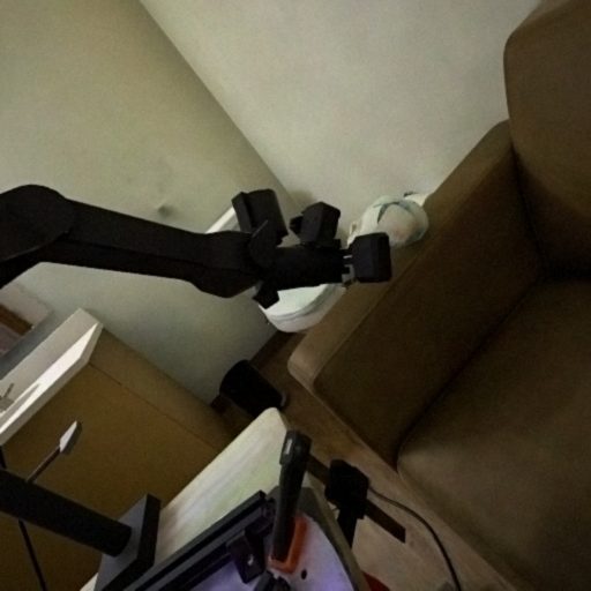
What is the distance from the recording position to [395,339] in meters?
0.547

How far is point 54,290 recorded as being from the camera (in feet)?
4.884

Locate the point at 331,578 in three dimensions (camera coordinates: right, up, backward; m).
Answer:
(0.027, -0.209, -0.238)

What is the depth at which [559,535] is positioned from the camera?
373 millimetres

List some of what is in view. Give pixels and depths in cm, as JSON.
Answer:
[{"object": "black waste bin", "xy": [246, 381], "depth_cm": 149.9}]

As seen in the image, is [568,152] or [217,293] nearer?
[217,293]

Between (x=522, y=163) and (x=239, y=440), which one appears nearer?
(x=239, y=440)

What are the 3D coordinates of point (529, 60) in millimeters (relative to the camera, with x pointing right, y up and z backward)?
(371, 373, -512)

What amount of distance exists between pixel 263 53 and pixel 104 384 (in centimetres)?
131.7

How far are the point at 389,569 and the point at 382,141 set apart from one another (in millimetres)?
1264

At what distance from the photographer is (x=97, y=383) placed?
1155mm

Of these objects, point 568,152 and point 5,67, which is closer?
point 568,152

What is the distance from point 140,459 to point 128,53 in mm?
1758

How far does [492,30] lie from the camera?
0.640 m

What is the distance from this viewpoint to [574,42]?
0.456m

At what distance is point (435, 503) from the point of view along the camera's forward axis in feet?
1.656

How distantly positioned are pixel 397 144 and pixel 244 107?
850mm

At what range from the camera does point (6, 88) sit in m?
1.310
